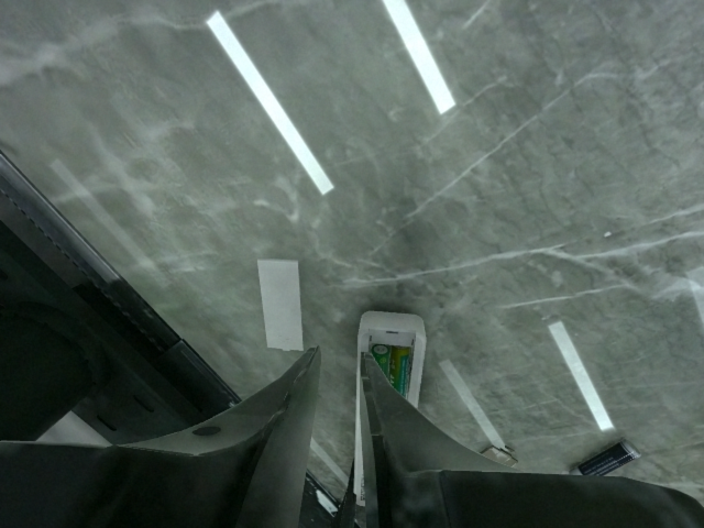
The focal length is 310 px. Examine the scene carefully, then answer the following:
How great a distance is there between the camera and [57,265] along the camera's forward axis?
0.192m

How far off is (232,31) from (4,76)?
0.122 metres

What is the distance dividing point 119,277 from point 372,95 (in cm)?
18.3

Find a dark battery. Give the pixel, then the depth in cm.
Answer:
(626, 448), 18.5 cm

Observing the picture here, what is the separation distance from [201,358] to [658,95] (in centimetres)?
27.5

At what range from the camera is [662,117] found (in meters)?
0.124

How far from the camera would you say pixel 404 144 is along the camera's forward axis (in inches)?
5.53

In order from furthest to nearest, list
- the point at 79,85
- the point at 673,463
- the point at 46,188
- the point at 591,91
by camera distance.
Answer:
the point at 673,463
the point at 46,188
the point at 79,85
the point at 591,91

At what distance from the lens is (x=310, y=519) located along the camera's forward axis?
0.877 ft

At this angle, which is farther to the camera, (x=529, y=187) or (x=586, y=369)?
(x=586, y=369)

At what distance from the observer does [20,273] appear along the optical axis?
16.0 cm

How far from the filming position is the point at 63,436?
0.852 ft

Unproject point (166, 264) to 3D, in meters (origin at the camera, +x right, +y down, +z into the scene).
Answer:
(-0.111, 0.000, 0.183)

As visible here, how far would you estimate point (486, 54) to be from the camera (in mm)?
124

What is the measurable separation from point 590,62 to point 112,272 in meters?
0.265

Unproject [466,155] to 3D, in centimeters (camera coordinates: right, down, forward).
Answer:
(5.2, -4.9, 13.9)

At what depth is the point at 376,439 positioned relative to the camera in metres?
0.065

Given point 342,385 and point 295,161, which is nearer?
point 295,161
